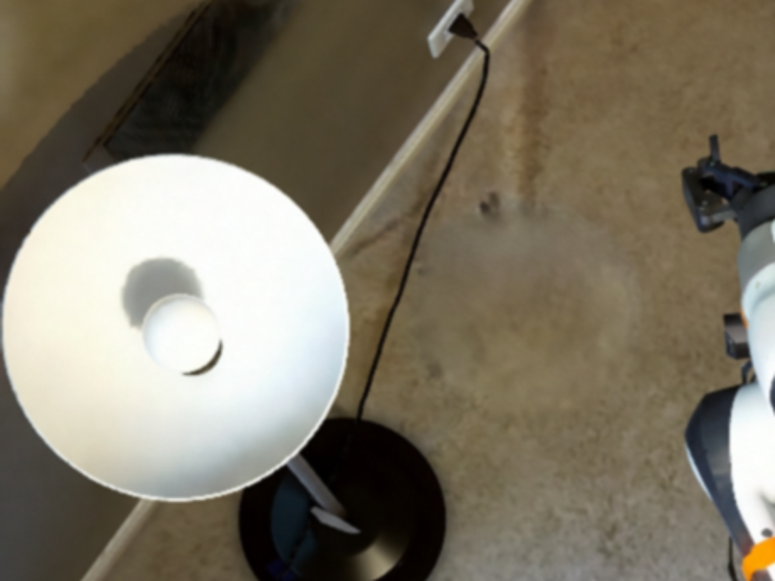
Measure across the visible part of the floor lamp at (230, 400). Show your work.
Physical size ≈ 21.1 cm
Opposite edges: (166, 499), (329, 250)
Apparent size = √((329 - 166)² + (499 - 250)²) = 298 px
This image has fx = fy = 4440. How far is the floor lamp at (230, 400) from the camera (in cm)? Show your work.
Distance from the camera = focal length · physical size / apparent size = 4440 · 21.1 / 298 = 314.4 cm
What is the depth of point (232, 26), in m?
3.569
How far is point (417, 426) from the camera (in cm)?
488.2
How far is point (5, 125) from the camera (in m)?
3.101
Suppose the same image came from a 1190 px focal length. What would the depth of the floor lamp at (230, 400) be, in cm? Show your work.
Distance from the camera = focal length · physical size / apparent size = 1190 · 21.1 / 298 = 84.3 cm
